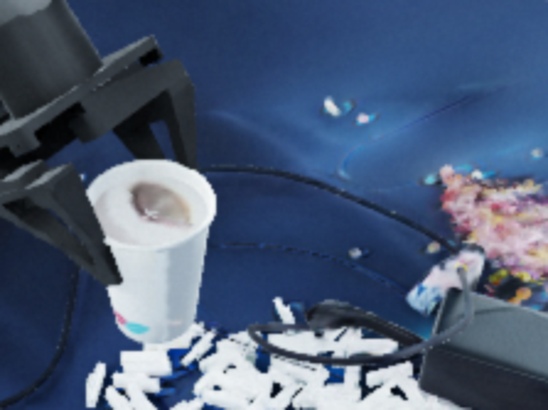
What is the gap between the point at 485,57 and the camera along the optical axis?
94.6cm

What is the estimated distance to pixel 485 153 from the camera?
2.801ft

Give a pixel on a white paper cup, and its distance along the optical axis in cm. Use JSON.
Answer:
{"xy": [173, 212], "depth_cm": 59.2}

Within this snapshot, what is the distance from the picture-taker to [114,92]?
0.56m

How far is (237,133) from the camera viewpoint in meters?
0.86

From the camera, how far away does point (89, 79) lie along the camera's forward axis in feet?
1.81

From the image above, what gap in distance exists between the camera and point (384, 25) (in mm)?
976

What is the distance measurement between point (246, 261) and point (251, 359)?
9.9 cm

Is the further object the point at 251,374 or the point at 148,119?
the point at 251,374

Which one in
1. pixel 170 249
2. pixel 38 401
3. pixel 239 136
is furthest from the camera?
pixel 239 136

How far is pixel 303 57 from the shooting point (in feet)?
3.08

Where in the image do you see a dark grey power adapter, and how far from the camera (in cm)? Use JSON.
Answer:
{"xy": [539, 396], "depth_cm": 63.2}

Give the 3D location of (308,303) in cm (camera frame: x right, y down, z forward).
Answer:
(2.3, 6.6, 73.3)

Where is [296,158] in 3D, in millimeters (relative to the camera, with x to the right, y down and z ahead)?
(17, -36, 841)

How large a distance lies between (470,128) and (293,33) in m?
0.19

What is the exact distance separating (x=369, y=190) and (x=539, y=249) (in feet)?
0.42

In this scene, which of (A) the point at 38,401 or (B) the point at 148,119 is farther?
(A) the point at 38,401

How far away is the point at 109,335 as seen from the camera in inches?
27.77

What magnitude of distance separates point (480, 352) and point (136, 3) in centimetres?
50.4
